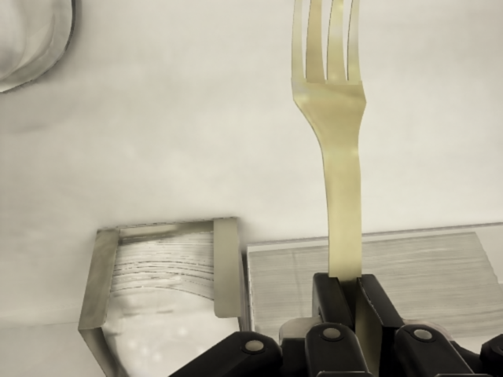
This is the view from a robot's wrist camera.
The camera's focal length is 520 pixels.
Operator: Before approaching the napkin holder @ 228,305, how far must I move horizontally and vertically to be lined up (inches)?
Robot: Left: 1.8 inches and down: 4.6 inches
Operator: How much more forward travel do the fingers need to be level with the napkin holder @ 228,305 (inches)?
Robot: Around 9.7 inches
